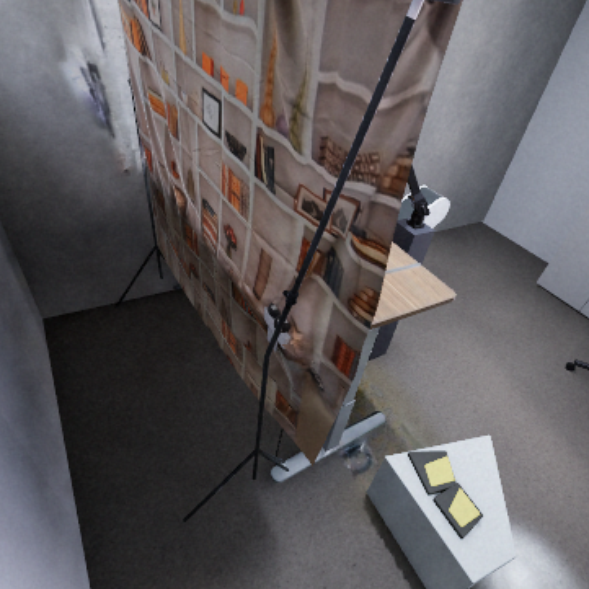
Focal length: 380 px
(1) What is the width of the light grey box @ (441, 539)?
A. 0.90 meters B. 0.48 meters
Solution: B
